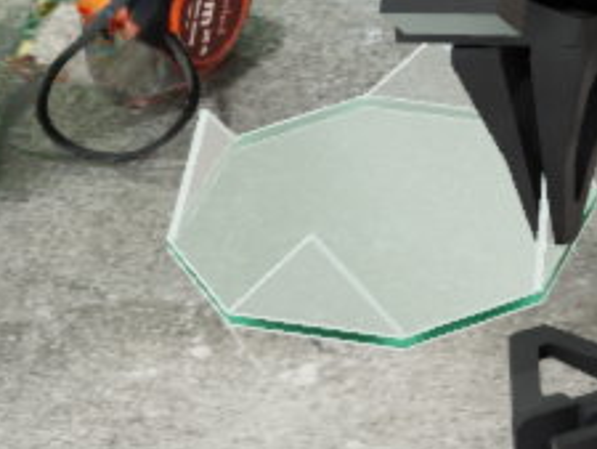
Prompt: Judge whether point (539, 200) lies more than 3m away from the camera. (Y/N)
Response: N.

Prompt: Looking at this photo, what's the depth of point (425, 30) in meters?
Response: 1.83

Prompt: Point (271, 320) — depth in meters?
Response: 1.90

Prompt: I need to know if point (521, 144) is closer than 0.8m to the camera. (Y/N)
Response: N.

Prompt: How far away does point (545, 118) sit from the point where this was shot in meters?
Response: 1.88

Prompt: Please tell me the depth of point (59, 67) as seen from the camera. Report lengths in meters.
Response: 2.12

